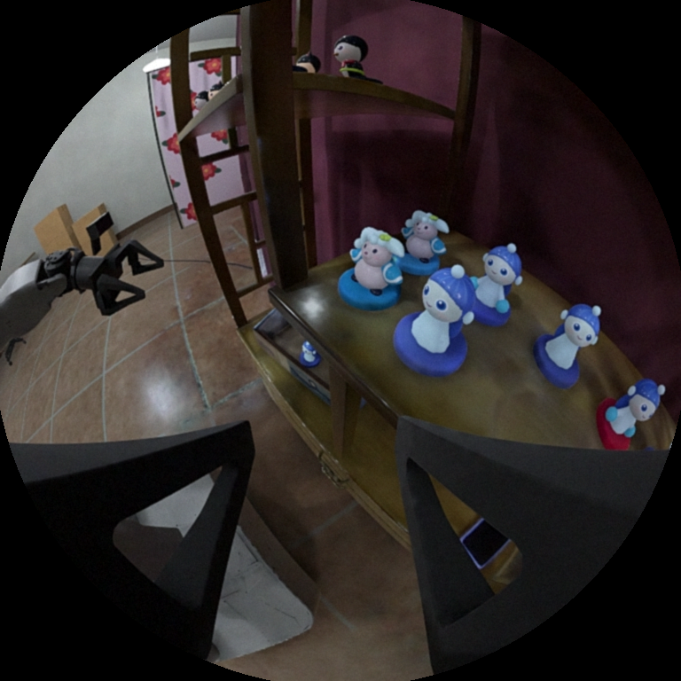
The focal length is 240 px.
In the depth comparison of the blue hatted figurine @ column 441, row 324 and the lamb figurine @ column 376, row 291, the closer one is the blue hatted figurine.
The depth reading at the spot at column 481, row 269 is 19.5 cm.
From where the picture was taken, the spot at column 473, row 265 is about 19.8 cm away.
